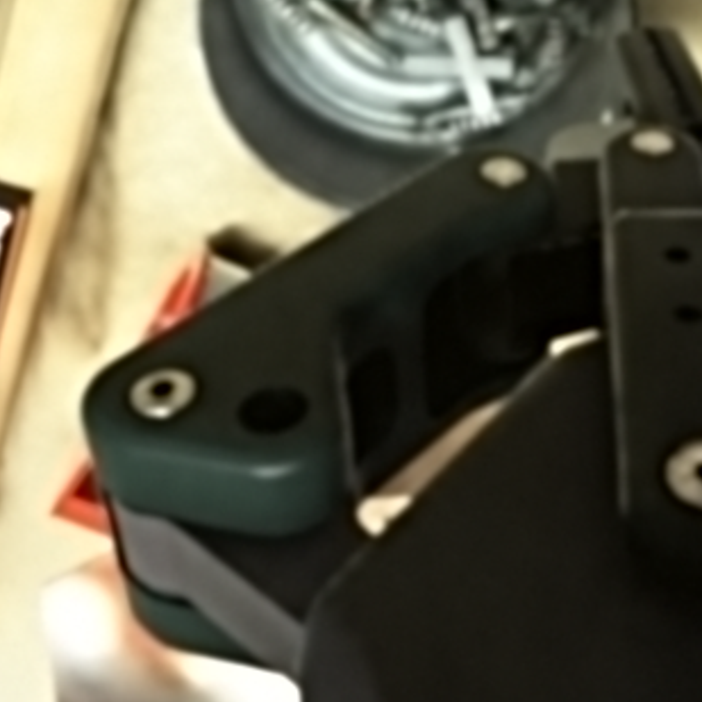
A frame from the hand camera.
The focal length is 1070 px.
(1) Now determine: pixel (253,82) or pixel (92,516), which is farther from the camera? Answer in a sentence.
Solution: That's pixel (92,516).
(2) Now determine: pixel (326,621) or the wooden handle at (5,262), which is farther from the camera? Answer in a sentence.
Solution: That's the wooden handle at (5,262).
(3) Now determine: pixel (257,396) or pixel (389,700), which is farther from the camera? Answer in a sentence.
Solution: That's pixel (257,396).
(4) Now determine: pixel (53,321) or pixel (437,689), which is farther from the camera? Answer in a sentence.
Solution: That's pixel (53,321).
